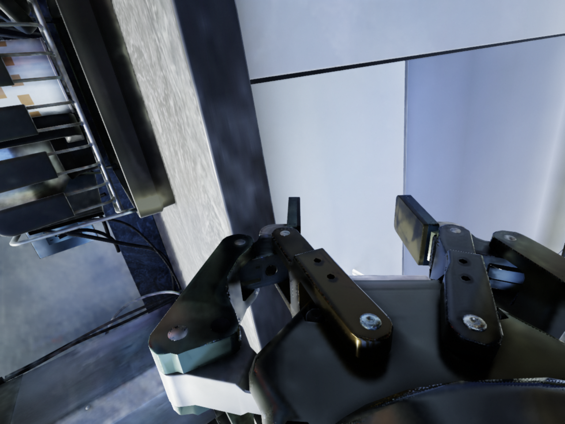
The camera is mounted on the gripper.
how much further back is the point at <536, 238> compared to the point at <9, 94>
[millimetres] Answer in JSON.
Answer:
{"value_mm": 329}
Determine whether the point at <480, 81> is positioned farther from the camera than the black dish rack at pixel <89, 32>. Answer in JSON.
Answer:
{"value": true}
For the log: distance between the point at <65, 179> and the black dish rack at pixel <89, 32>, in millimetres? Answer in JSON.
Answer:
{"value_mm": 216}
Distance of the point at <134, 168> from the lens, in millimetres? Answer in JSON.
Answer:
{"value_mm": 320}
